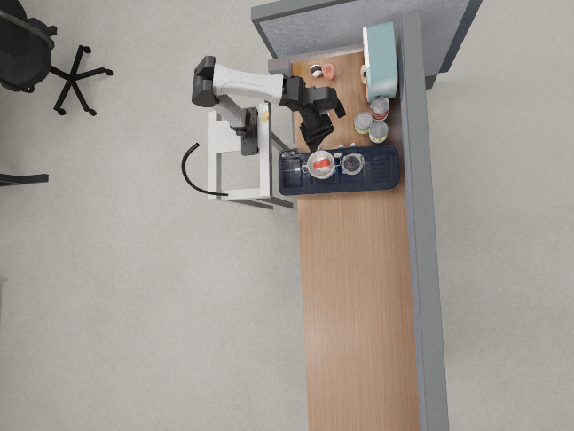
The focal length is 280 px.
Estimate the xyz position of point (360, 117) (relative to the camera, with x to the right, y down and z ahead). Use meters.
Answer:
(0.265, -0.353, 0.997)

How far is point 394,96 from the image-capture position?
968mm

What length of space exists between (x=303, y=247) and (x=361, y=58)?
0.759 m

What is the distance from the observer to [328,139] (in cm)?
107.2

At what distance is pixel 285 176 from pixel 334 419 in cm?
89.6

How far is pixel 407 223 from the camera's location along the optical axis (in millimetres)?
979

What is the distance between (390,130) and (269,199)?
2.164 ft

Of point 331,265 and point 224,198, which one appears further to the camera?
point 224,198

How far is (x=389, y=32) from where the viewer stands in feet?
2.878

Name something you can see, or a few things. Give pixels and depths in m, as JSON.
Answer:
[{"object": "silver metal colander", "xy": [326, 171], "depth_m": 1.007}]

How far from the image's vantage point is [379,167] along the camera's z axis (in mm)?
975

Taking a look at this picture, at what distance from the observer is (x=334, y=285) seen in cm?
104.1

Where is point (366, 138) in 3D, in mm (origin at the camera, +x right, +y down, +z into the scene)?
(297, -285, 1031)

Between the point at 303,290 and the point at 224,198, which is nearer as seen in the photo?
the point at 303,290

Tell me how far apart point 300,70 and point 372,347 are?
1.083 m

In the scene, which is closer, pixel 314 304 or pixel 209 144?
pixel 314 304

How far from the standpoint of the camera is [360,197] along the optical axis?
1.028 meters

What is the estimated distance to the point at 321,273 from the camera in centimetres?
105.7
